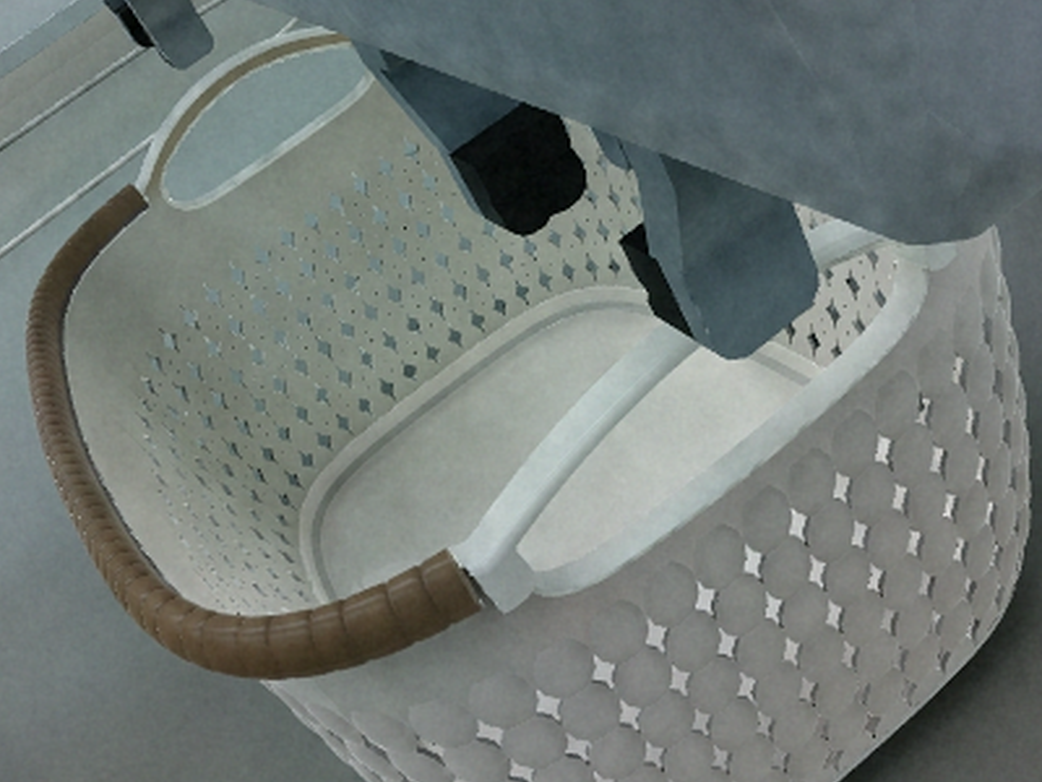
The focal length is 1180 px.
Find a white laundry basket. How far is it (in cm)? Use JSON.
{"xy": [616, 658], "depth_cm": 23.6}
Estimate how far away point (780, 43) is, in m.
0.078
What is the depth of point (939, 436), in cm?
25.6
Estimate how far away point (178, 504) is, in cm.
37.8
